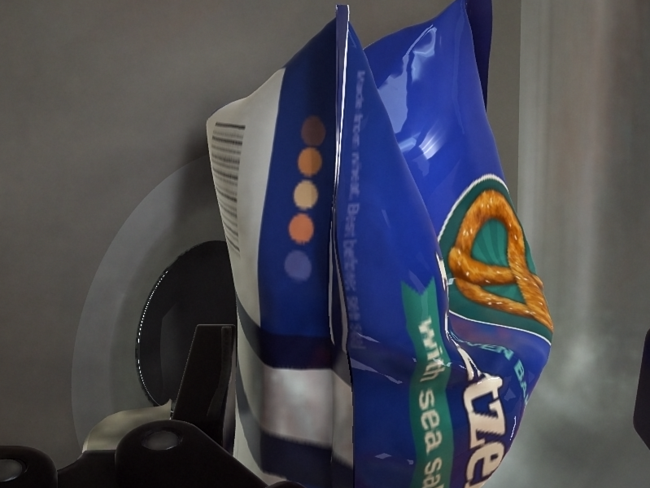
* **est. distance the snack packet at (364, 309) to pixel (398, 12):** 131 mm
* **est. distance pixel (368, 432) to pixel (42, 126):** 80 mm
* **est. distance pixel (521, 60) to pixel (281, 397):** 209 mm
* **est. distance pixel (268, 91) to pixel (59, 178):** 47 mm
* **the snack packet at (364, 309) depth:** 144 mm
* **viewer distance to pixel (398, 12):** 250 mm
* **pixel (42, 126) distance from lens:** 163 mm
